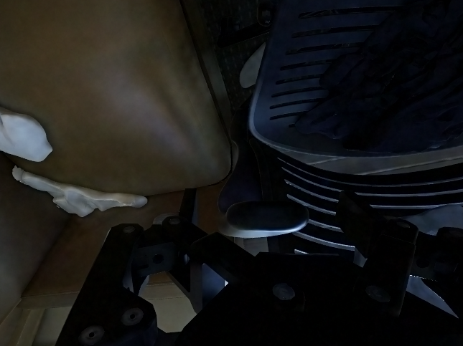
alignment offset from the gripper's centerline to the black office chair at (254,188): 0.9 in to the right, 2.9 in down
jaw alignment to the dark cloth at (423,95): 11.6 in to the right, 1.7 in up
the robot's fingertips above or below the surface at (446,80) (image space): below
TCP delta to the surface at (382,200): 10.1 in to the right, 5.0 in down, 9.8 in forward
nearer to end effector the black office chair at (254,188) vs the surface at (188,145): the black office chair at (254,188)
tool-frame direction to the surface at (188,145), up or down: down
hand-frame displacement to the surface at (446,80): 12.2 in to the right, 2.5 in up, 10.2 in forward
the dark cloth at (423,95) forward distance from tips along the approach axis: 10.8 in
